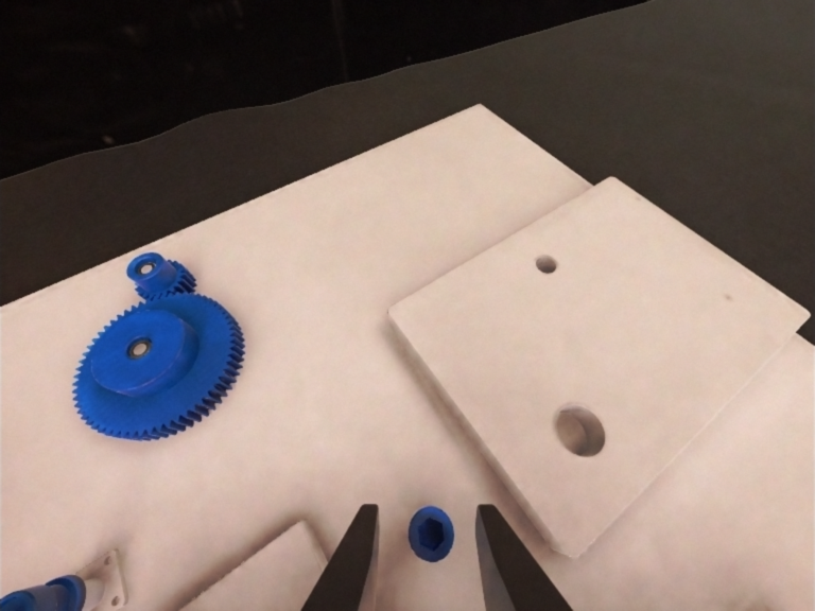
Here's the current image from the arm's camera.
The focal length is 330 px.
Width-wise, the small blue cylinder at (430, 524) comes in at 1.3 cm.
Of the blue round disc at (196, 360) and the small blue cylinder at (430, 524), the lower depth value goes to the small blue cylinder.
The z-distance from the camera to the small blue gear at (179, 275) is 15.3 cm.
